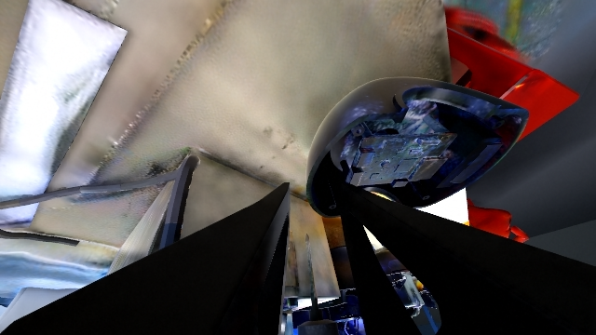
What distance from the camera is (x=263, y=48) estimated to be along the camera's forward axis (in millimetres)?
82

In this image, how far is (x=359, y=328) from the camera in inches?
18.82

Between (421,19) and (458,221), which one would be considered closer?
(421,19)

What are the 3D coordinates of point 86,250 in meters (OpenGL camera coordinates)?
(-0.206, -0.081, -0.177)

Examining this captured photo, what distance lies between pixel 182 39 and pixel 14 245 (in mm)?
229

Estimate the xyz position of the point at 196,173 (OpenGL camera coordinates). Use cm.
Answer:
(-5.9, -0.3, -10.5)

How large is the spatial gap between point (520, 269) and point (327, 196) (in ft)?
0.314

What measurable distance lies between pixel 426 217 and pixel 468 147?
8.5 cm

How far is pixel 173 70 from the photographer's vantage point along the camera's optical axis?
0.083m

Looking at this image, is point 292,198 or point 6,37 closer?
point 6,37

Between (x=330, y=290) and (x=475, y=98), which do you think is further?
(x=330, y=290)

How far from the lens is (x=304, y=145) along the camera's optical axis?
127 millimetres

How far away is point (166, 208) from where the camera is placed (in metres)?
0.085

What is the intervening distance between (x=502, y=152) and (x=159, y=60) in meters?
0.169

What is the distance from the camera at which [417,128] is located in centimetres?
11.1

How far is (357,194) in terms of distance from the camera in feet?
0.212

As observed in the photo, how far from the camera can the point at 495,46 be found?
842 mm
